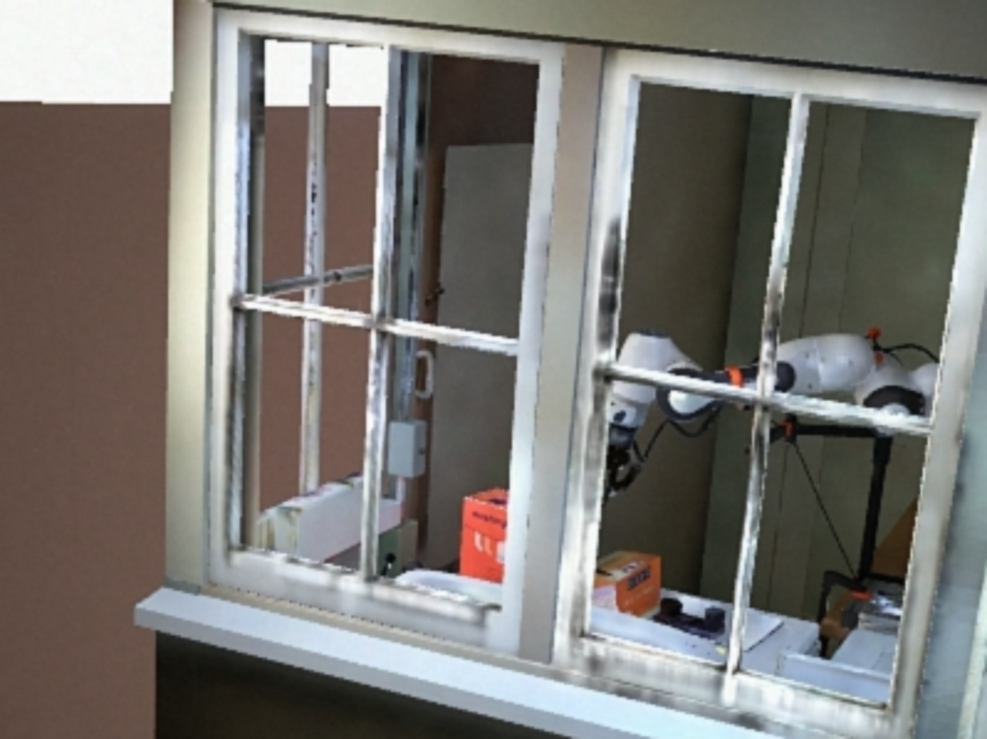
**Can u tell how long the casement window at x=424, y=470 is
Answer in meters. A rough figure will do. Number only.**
0.9

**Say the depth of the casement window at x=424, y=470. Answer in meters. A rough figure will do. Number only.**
2.4

